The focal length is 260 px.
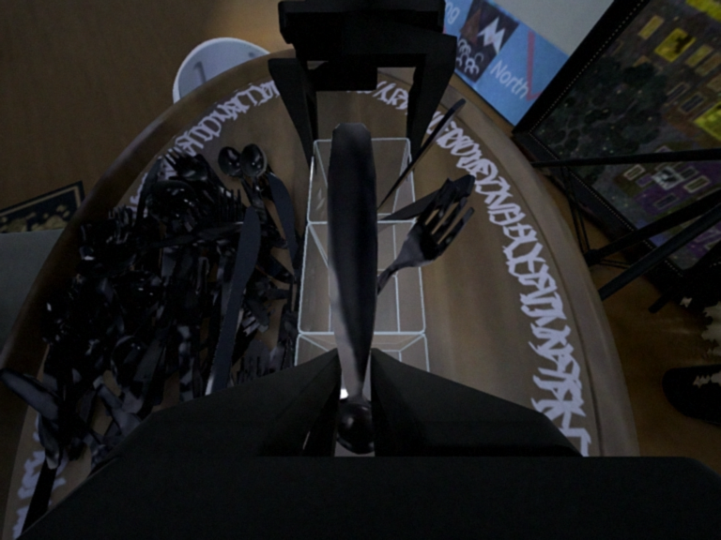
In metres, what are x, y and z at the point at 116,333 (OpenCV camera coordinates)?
(-0.224, 0.058, 0.241)

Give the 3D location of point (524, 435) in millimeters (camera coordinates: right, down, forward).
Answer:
(20, 20, 31)

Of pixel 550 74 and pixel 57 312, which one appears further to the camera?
pixel 550 74

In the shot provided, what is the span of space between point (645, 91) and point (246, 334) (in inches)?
35.22

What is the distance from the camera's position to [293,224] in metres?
0.28

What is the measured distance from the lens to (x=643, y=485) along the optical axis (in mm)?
26

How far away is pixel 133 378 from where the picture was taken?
19.3 cm

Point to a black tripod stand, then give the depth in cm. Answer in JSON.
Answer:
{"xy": [708, 203], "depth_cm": 37.9}

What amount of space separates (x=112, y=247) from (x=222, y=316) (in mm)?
127

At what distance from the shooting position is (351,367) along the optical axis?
8.9cm

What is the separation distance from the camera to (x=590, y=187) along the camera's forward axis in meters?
0.69

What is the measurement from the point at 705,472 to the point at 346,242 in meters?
0.06

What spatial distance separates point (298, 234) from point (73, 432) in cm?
23.8

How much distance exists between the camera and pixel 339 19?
0.16 m

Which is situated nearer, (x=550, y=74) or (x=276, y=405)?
(x=276, y=405)

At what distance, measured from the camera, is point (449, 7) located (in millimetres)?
879

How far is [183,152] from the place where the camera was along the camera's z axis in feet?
1.02

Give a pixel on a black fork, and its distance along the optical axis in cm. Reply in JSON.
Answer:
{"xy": [421, 238], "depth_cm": 15.7}
